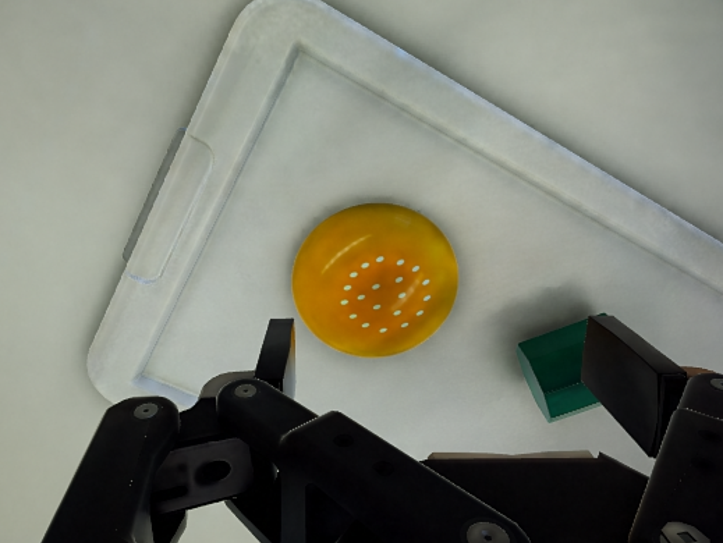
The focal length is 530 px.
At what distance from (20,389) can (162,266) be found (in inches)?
3.99

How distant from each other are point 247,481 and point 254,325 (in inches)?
5.22

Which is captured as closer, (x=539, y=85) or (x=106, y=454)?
(x=106, y=454)

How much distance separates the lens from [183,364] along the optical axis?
0.243 meters

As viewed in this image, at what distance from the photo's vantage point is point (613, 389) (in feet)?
0.474

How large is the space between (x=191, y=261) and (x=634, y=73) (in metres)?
0.195

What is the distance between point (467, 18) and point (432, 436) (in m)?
0.191

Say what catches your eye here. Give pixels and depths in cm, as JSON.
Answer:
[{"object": "orange toy", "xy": [378, 295], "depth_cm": 21.5}]

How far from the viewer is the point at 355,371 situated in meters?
0.251

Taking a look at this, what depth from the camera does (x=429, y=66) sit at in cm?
20.5

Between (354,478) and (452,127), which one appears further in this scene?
(452,127)

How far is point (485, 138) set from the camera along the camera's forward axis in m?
0.207

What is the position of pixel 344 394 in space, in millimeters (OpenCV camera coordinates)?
(-8, 58, 256)

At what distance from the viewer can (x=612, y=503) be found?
0.085 meters

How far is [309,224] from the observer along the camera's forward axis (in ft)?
0.726

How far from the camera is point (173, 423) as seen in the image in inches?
3.96

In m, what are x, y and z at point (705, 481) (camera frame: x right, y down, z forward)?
(0.051, 0.031, 0.081)

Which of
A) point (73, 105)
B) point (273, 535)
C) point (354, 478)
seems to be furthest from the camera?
point (73, 105)
